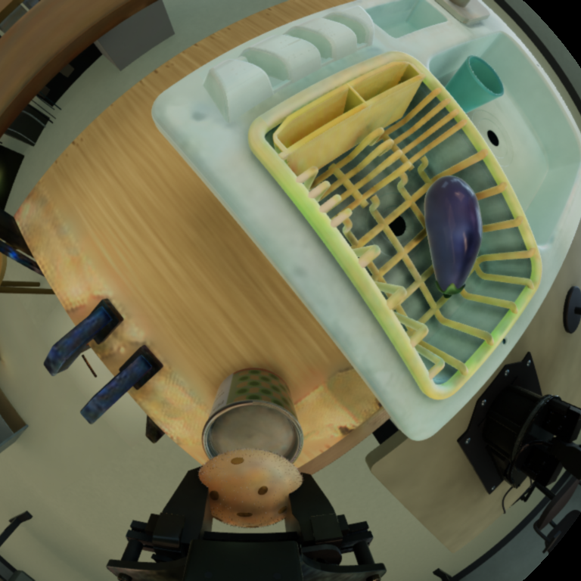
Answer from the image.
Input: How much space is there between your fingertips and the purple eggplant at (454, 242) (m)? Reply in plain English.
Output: roughly 0.177 metres
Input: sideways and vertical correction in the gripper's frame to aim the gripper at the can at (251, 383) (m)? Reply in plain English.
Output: The alignment correction needed for the can at (251, 383) in the end effector's frame is 0.002 metres right and 0.030 metres up.
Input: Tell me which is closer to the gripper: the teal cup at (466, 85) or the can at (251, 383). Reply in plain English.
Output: The can sits closer.
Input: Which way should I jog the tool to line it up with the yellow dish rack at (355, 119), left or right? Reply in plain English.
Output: It's right for the yellow dish rack at (355, 119).
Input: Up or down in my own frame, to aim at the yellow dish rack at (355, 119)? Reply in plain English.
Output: Camera frame says up.
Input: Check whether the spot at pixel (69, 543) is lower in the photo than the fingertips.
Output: Yes.
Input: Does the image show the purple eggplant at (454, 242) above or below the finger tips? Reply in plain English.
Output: The purple eggplant at (454, 242) appears above the finger tips in the image.
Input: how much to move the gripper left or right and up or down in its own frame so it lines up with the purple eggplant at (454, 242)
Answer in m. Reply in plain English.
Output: The gripper should go 0.122 metres right and 0.126 metres up.
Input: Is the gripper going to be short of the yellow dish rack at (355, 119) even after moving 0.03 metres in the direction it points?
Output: No.
